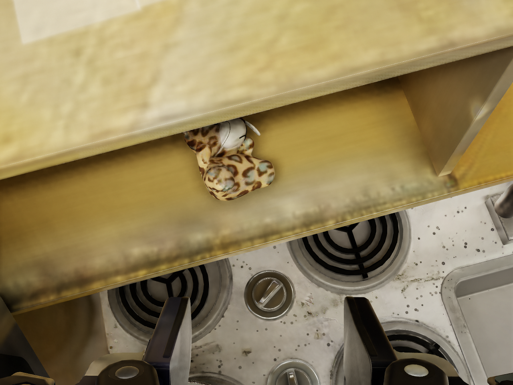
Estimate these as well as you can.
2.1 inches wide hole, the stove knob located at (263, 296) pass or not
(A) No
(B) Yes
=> B
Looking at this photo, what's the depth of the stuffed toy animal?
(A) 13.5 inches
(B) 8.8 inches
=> A
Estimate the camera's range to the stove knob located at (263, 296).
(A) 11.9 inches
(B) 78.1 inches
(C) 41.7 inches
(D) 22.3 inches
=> D
